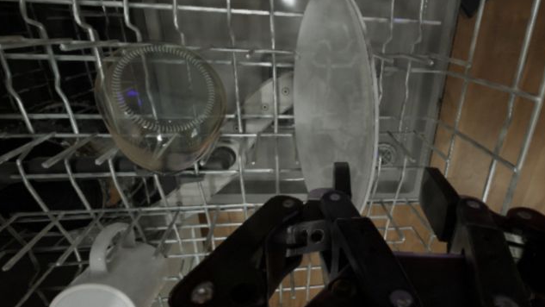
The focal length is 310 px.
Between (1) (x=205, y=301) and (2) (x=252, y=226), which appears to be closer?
(1) (x=205, y=301)

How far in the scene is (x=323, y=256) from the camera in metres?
0.123

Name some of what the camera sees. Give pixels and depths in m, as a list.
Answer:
- white mug (98,291): 0.349 m
- clear glass container (188,96): 0.225 m

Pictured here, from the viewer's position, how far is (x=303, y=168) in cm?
35.9

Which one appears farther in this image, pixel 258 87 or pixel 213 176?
pixel 213 176

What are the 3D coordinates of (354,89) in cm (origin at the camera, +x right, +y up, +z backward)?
(6.3, 4.7, -22.8)

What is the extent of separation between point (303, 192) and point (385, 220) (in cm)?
45.2

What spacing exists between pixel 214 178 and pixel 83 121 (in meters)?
0.368

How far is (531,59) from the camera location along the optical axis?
859 mm

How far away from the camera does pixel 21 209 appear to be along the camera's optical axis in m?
0.660

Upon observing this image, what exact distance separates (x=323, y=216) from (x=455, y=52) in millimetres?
977

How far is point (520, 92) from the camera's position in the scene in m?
0.221

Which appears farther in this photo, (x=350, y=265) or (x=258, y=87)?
(x=258, y=87)

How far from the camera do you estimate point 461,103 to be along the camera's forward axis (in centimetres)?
30.8

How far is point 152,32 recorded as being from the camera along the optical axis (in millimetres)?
729

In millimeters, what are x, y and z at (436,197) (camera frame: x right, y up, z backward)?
(77, -21, -133)

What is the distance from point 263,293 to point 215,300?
12 millimetres

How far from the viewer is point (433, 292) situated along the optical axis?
0.249ft
